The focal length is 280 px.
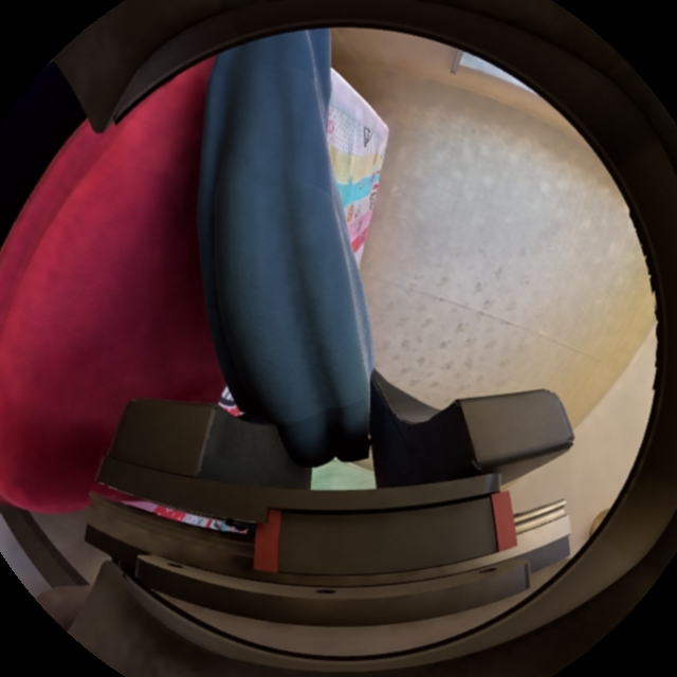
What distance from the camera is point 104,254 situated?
79mm

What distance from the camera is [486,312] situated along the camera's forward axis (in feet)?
4.906

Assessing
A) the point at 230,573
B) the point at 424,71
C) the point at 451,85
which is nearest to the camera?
the point at 230,573

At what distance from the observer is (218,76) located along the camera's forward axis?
0.064 m

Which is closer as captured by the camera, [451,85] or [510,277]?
[451,85]

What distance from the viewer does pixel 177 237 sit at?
111 millimetres

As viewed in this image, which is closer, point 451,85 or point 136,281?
point 136,281

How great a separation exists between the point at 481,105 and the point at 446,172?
0.440m

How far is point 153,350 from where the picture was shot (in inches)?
4.98

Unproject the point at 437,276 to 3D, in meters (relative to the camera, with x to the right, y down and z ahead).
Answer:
(0.562, -0.351, 1.472)

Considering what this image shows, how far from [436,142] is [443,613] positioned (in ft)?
5.028

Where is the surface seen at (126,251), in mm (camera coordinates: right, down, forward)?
(-89, -37, 88)

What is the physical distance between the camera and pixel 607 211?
0.900 metres

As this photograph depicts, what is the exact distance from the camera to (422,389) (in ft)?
6.396

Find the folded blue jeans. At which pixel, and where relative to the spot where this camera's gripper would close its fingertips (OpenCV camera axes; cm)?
(250,204), offset (-2.2, -4.5, -8.6)

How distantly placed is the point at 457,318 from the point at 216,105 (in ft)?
5.557

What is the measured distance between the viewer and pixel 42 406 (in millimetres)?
65

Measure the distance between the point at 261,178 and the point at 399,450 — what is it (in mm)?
80
